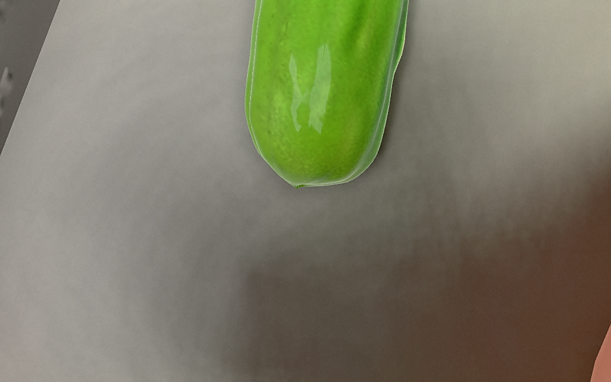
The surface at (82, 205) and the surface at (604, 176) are 18.9 centimetres apart.
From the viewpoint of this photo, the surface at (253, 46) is 16.7 centimetres away.
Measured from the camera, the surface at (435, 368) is 20.4 centimetres away.
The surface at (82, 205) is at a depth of 21.2 centimetres.
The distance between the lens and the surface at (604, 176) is 19.0 centimetres.
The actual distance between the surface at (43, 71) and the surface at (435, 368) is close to 18.2 centimetres.
